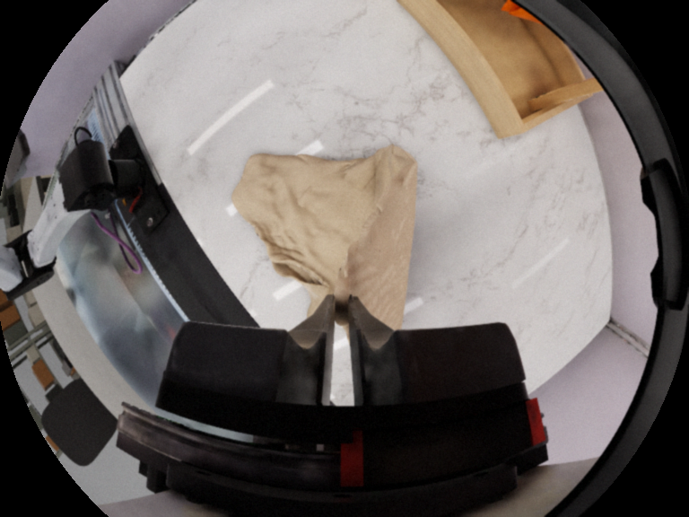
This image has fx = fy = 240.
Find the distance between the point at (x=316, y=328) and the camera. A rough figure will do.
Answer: 9 centimetres.
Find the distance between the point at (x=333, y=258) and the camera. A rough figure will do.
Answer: 31 centimetres.
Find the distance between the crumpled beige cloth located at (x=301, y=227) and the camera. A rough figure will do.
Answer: 30 centimetres.
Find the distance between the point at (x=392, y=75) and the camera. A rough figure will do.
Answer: 25 centimetres.
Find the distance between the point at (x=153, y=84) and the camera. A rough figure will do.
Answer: 24 centimetres.
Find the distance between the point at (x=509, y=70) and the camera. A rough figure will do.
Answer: 23 centimetres.
